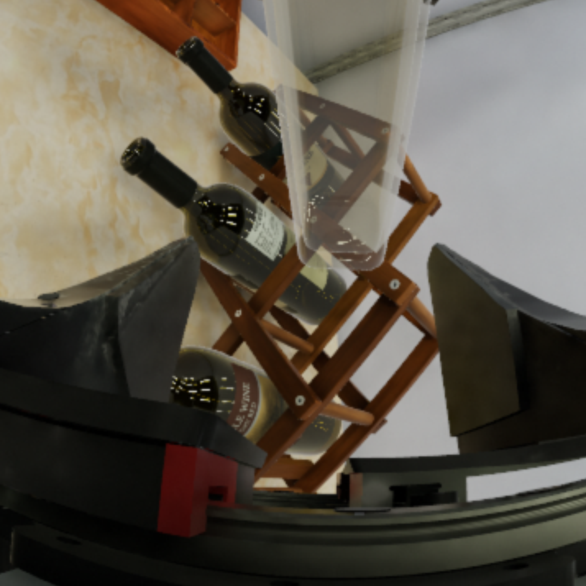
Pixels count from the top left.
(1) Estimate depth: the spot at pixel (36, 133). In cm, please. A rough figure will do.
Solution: 28
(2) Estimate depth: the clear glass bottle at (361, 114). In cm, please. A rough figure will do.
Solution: 14
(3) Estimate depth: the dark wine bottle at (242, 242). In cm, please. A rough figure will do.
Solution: 34
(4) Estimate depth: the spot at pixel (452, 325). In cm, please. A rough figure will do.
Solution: 12
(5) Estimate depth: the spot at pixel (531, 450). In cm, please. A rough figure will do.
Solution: 7
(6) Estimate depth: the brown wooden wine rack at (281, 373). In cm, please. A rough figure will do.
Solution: 30
